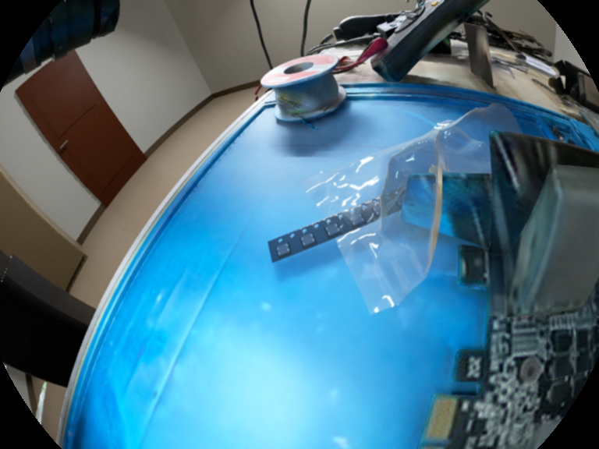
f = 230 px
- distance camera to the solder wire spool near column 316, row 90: 120mm
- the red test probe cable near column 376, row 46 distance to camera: 124mm
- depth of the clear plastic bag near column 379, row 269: 62mm
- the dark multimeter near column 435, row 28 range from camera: 92mm
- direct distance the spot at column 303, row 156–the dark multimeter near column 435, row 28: 137mm
